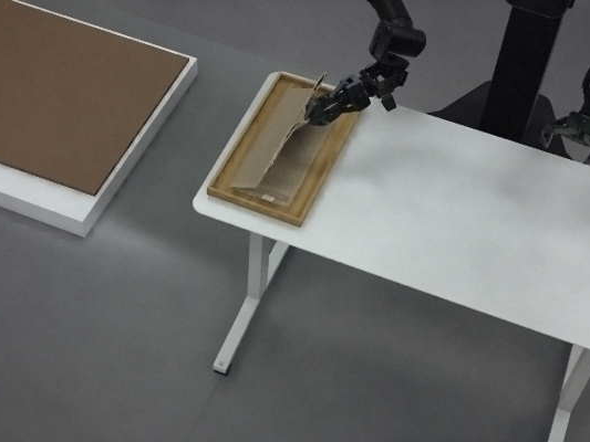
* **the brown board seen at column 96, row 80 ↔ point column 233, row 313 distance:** 108 cm
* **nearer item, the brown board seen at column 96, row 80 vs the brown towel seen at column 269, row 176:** The brown towel
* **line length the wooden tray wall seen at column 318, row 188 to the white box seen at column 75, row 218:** 113 cm
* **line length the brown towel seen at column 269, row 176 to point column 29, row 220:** 121 cm
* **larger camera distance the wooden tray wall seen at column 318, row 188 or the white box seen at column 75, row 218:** The white box
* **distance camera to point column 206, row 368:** 328 cm
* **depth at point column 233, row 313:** 341 cm
